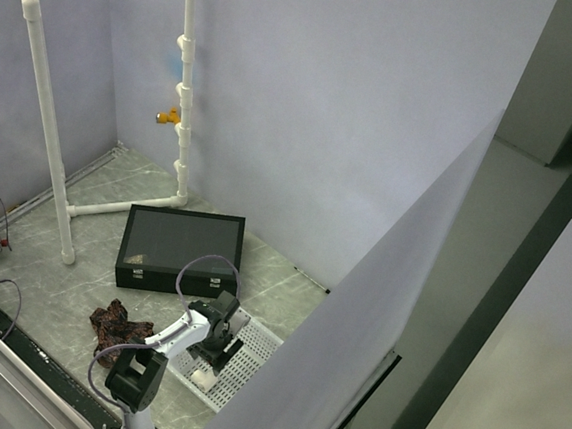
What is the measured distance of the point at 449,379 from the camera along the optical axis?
113.39 inches

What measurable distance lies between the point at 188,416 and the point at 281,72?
3.005 feet

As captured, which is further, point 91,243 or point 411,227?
point 91,243

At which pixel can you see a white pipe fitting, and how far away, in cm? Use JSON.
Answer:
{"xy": [204, 383], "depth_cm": 186.5}

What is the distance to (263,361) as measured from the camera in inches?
77.15

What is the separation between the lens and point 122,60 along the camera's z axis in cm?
222.1

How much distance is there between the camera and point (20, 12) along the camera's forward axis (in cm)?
186.8

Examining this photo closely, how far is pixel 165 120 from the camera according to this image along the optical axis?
83.73 inches

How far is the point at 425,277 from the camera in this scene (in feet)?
6.10

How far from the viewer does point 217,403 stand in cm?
187.0

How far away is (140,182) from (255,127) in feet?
1.87

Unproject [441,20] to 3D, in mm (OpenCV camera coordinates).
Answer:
(311, -387, 1418)

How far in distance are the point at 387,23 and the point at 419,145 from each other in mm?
290

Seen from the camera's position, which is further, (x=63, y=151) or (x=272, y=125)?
(x=63, y=151)

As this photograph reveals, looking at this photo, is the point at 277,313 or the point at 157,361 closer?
the point at 157,361

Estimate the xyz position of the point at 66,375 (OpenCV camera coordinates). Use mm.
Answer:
(-579, 424, 1870)

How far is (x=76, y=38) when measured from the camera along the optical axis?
2.08 metres

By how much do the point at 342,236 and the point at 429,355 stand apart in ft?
3.85
